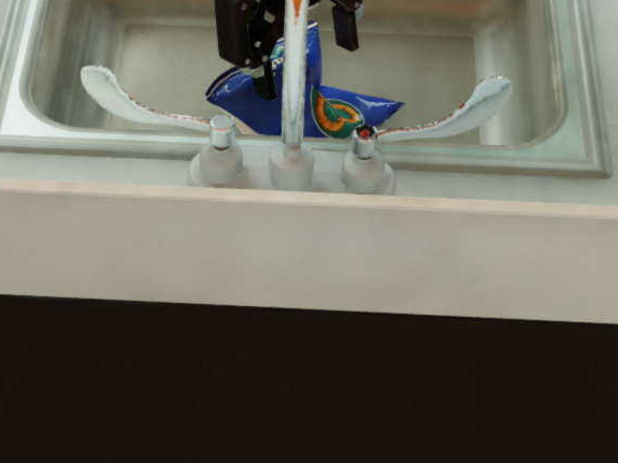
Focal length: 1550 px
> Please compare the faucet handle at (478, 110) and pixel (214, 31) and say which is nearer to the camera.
faucet handle at (478, 110)
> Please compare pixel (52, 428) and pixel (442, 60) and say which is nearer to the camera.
pixel (52, 428)
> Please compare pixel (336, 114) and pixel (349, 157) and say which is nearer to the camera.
pixel (349, 157)
